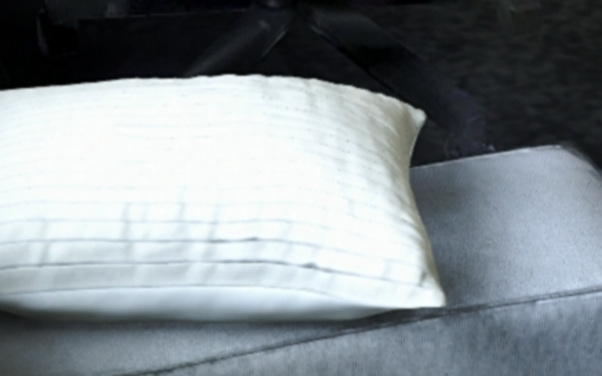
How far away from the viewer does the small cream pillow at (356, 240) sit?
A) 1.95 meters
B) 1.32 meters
A)
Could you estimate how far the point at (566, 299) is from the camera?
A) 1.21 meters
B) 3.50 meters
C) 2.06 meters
C)
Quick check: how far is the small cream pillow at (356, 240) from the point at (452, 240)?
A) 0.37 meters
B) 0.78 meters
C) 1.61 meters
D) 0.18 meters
D)
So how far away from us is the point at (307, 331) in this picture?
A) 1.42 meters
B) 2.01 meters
B)
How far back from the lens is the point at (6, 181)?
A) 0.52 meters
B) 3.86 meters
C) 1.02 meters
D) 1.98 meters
D)
